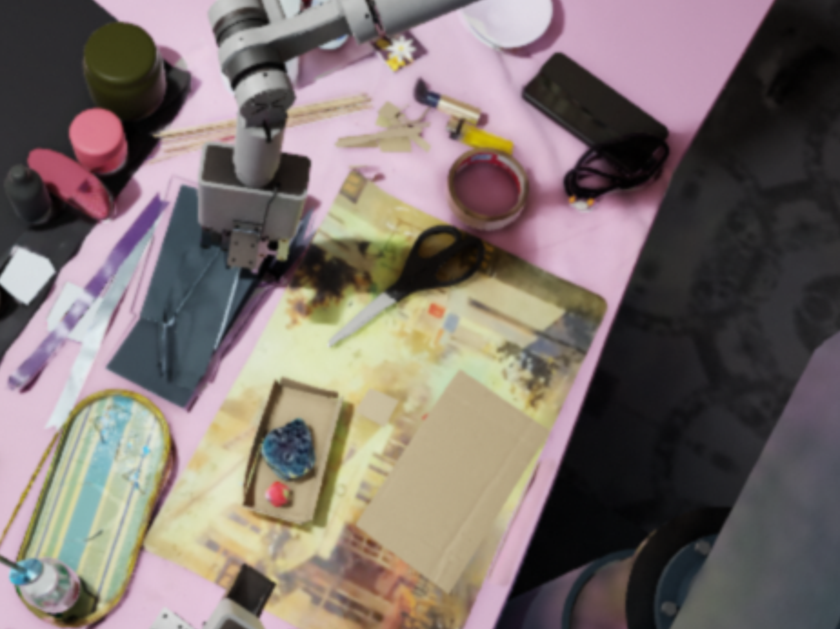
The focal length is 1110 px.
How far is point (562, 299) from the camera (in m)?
1.238
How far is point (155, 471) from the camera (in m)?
1.146
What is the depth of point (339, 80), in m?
1.314
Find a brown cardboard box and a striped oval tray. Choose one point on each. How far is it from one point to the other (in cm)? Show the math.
Brown cardboard box: pixel (288, 406), depth ≈ 117.3 cm
Striped oval tray: pixel (97, 544), depth ≈ 111.9 cm
Offset across the image ≈ 23.4 cm
Depth offset = 117.3 − 111.9 = 5.4 cm
Straight-line distance = √(offset across the image² + depth offset²) = √(23.4² + 5.4²) = 24.0 cm
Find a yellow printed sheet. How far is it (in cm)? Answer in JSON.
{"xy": [362, 595], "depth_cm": 112.0}
